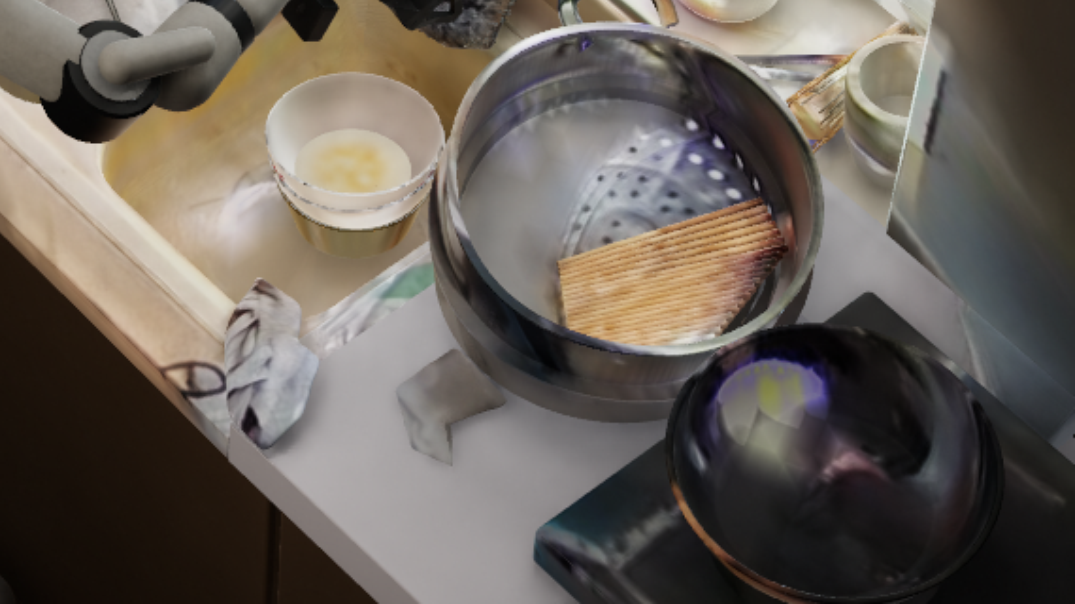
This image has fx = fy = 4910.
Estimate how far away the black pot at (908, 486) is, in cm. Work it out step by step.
Physical span ≈ 27.9 cm
Edge pixels: (666, 463), (1002, 463)
Span in the image = 1002 - 666 = 336 px
Distance from the camera = focal length × physical span / span in the image = 4910 × 27.9 / 336 = 407.7 cm
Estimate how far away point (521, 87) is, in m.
4.323
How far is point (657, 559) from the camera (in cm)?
408.1
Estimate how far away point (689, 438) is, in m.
4.086
